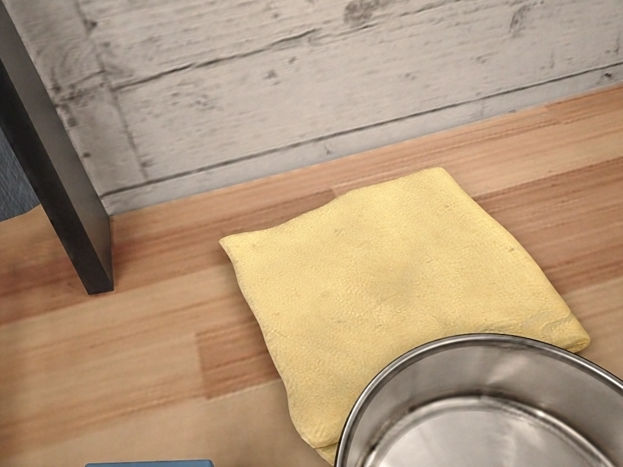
Compute the norm of the vector from the spot at [221, 391] to the spot at [552, 379]. [centimeters] Round it. Reply in plain English.
Answer: As the crow flies, the spot at [221, 391] to the spot at [552, 379] is 11 cm.
Looking from the camera, how much further away is the spot at [218, 386] than the spot at [492, 351]? [centimeters] Round it. Reply in plain English.
Answer: Depth-wise, the spot at [218, 386] exceeds the spot at [492, 351] by 4 cm.
What's the depth to the spot at [75, 452]? [centimeters] Round it. Reply in plain English.
Answer: The estimated depth of the spot at [75, 452] from the camera is 20 cm.
Find the depth of the spot at [203, 420]. [centimeters] Round it. Reply in plain English.
Answer: Along the camera's viewing axis, the spot at [203, 420] is 21 cm out.
